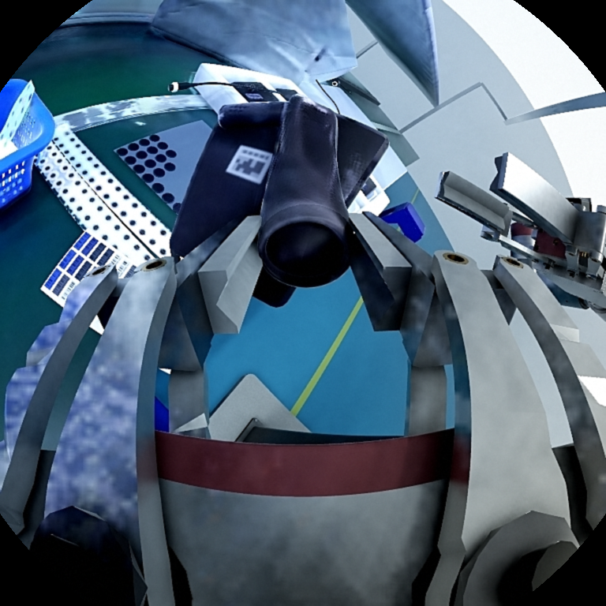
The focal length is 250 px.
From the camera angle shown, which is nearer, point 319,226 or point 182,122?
point 319,226

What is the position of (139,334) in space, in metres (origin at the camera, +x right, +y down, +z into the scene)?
(-0.021, 0.004, 0.028)

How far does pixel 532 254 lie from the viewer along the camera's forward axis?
143 mm

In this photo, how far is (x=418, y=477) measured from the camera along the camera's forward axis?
17 millimetres

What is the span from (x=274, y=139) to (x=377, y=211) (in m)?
0.48

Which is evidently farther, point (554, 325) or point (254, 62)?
point (254, 62)

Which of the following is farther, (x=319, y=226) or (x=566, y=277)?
(x=566, y=277)

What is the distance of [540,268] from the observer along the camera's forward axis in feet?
0.51

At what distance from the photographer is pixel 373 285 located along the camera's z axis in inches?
3.00

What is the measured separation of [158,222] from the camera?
9.98 inches

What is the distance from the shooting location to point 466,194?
0.462ft

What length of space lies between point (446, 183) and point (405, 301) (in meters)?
0.13

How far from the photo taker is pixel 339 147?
115mm

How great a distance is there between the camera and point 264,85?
1.402 ft

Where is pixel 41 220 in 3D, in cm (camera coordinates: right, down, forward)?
(-27.4, -8.6, 15.4)

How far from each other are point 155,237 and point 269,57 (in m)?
0.70

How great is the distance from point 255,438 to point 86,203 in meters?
0.72
